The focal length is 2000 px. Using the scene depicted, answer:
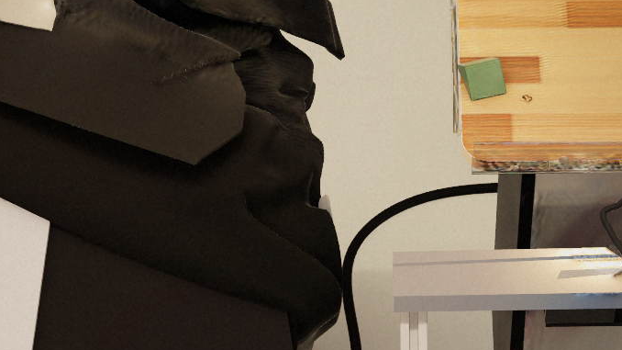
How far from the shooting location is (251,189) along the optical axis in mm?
1518

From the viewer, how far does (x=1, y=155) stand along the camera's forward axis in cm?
158.1

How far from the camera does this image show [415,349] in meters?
1.44

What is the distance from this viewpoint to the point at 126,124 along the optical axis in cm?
154.7

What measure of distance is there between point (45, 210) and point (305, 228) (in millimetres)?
207

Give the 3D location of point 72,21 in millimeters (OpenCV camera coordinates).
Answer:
(-194, -125, 1636)

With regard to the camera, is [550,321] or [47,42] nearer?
[550,321]

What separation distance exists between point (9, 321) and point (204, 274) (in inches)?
5.92

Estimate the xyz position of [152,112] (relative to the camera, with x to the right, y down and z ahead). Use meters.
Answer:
(-0.123, -0.048, 1.553)

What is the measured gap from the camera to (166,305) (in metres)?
1.52

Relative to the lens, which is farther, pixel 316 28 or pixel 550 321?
pixel 316 28

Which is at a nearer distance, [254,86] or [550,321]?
[550,321]

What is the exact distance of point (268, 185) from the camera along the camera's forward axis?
4.976 feet

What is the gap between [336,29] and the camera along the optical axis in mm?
1619

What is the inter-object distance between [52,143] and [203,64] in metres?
0.13

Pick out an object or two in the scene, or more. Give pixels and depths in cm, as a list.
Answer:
- green triangular block (488, 76): 156.2 cm

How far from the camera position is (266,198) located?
1521 mm

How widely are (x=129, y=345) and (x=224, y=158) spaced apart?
162 mm
